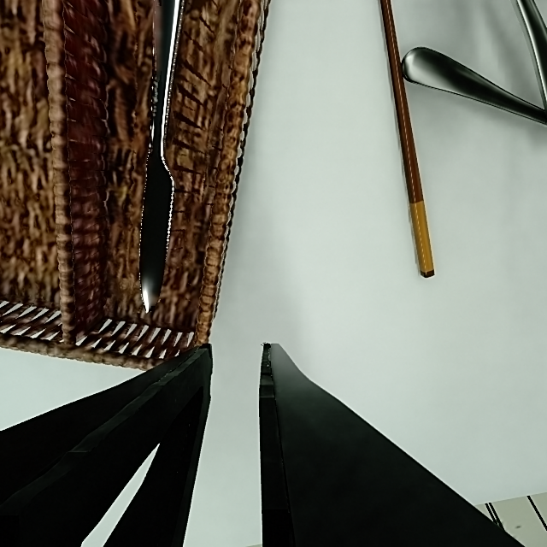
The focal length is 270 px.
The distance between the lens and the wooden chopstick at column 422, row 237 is 182 mm.
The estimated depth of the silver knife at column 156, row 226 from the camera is 175 mm.
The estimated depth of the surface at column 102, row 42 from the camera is 143 mm.
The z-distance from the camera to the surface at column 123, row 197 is 171 mm.
